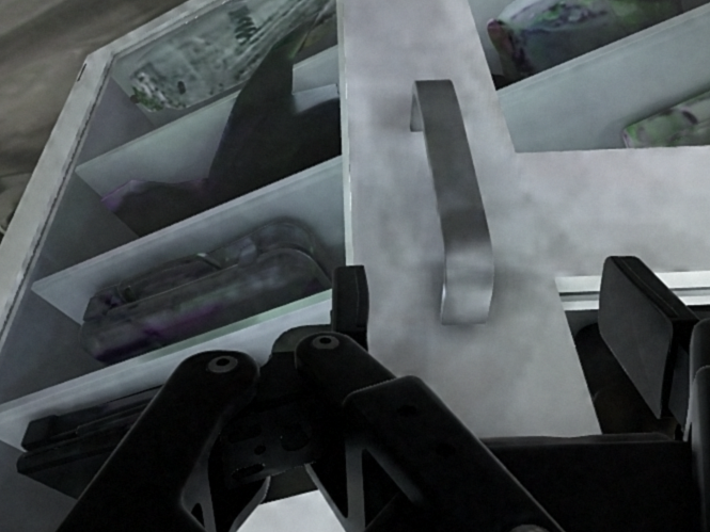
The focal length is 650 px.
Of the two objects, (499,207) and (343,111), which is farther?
(343,111)

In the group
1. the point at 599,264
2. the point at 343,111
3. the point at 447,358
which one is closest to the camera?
the point at 447,358

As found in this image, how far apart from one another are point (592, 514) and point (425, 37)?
0.259 metres

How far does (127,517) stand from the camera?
0.272 ft

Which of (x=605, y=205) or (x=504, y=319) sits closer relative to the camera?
(x=504, y=319)

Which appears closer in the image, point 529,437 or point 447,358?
point 529,437

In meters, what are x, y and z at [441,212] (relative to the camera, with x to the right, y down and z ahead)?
(0.025, -0.015, 0.188)

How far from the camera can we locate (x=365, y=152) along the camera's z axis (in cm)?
24.7

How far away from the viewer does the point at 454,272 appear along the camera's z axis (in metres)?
0.179

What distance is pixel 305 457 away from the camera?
122mm

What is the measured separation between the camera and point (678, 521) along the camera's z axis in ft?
0.268

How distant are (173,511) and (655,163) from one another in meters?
0.216

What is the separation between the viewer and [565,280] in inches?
8.06

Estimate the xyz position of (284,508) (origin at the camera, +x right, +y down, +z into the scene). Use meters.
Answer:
(-0.050, 0.171, 0.468)

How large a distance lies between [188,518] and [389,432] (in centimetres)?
2.8

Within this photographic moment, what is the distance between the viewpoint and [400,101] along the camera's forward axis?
26.9cm

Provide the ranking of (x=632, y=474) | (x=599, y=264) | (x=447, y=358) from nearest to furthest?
(x=632, y=474) → (x=447, y=358) → (x=599, y=264)

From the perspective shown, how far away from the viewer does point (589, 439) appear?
98 mm

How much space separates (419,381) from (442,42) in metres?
0.235

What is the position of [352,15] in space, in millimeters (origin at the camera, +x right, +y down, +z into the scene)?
(-1, -123, 319)

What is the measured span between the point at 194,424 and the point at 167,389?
12 mm

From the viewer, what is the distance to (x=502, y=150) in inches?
9.67

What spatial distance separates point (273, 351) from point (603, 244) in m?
0.129
